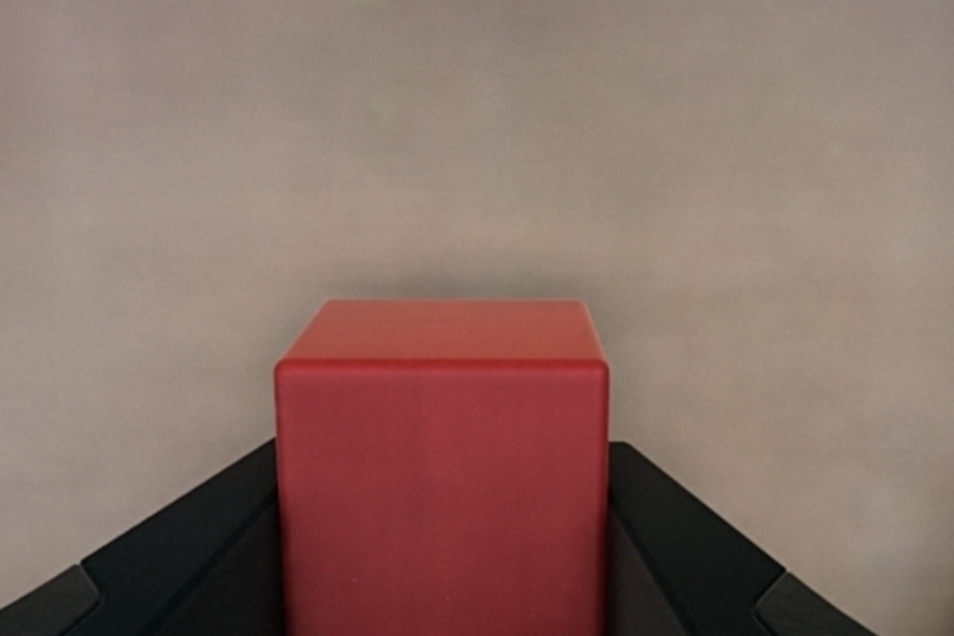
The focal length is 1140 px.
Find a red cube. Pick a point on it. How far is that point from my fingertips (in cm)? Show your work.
Where the fingertips would meet: pixel (451, 460), depth ≈ 12.4 cm
Red cube: pixel (408, 421), depth ≈ 10.2 cm
Forward = object depth - fingertip depth = 10.2 - 12.4 = -2.2 cm
Right of the fingertips ≈ -0.3 cm
Down from the fingertips ≈ -0.5 cm
Distance = sqrt(forward^2 + right^2 + down^2) = sqrt((-2.2)^2 + (-0.3)^2 + (-0.5)^2) = 2.3 cm
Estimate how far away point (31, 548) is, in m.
0.160
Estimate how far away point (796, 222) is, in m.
0.148
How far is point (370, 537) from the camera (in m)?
0.104
